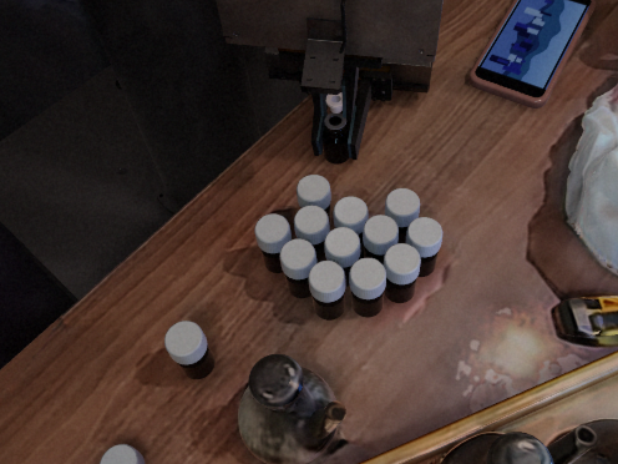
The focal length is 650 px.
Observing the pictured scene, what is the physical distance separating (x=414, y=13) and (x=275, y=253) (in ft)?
0.674

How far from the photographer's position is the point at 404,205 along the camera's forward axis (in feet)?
1.638

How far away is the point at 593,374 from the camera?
0.441 meters

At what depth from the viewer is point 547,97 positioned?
60.1cm

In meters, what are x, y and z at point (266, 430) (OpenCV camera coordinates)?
(-0.028, 0.130, 0.432)

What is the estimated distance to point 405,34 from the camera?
435 mm

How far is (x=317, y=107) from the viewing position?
0.527 metres

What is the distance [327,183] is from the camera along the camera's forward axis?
515mm

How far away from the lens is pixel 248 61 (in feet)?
3.674

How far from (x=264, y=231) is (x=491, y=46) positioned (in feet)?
1.033

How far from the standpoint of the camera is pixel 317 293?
47.1 centimetres

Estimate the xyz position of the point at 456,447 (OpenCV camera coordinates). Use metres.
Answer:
(0.097, 0.141, 0.430)

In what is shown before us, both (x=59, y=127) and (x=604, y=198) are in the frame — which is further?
(x=59, y=127)

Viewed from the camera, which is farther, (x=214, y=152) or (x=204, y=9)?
(x=214, y=152)

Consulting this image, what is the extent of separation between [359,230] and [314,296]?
64 mm

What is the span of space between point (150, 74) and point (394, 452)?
49.0 centimetres

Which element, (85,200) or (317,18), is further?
(85,200)
